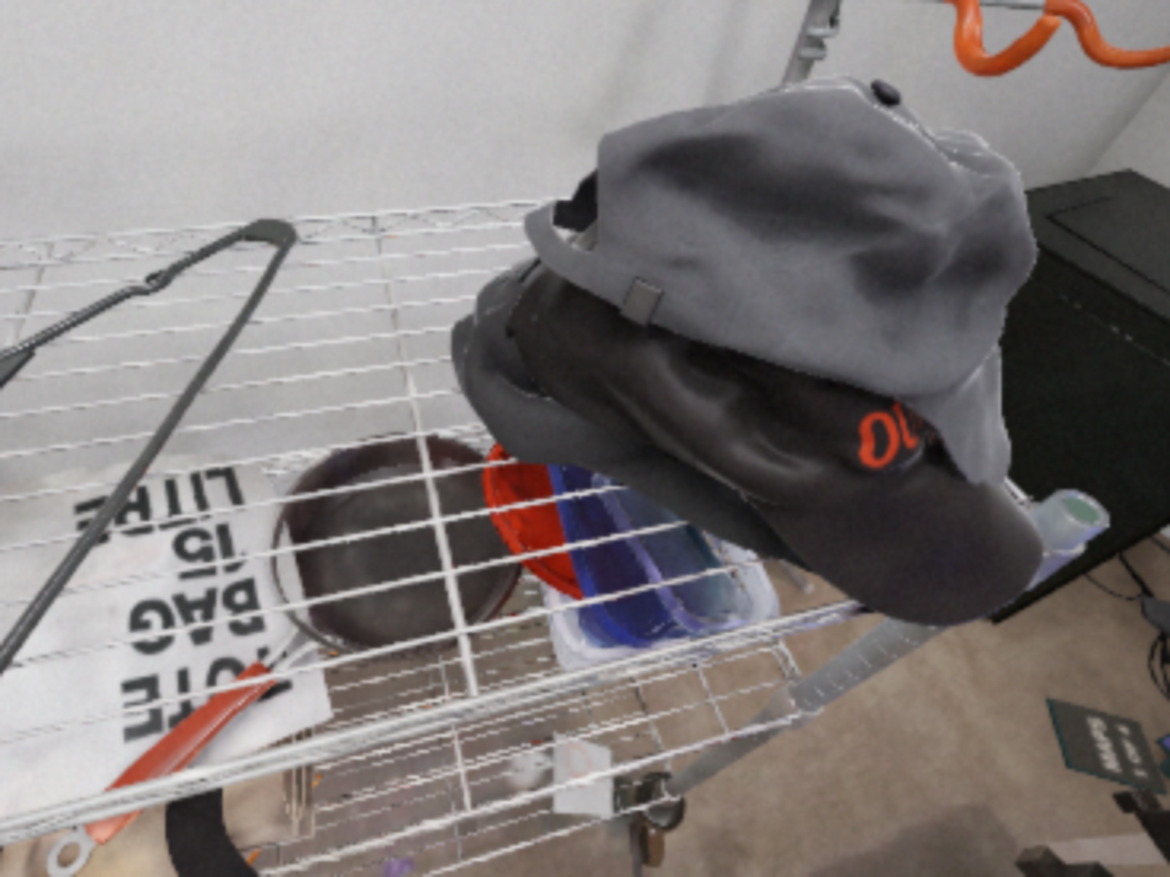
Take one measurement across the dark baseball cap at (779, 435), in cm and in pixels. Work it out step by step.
True size: about 28.3 cm
Endpoints: (540, 276), (1020, 596)
Size in the image = sqrt((1020 - 540)^2 + (596 - 276)^2) = 577 px
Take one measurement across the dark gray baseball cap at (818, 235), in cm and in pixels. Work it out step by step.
True size: about 11.6 cm
Endpoints: (760, 358), (891, 85)
Size in the image = sqrt((891 - 760)^2 + (358 - 85)^2) = 303 px
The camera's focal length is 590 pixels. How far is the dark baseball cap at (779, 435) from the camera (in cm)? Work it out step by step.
Depth = focal length * true size / size in the image = 590 * 28.3 / 577 = 28.9 cm
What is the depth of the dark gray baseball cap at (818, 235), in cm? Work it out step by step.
Depth = focal length * true size / size in the image = 590 * 11.6 / 303 = 22.6 cm
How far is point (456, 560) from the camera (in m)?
0.62
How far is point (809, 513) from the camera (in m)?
0.28
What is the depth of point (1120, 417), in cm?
103.0
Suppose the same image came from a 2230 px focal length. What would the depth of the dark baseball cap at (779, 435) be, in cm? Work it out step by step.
Depth = focal length * true size / size in the image = 2230 * 28.3 / 577 = 109.4 cm
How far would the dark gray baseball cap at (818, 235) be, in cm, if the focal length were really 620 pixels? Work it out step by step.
Depth = focal length * true size / size in the image = 620 * 11.6 / 303 = 23.7 cm
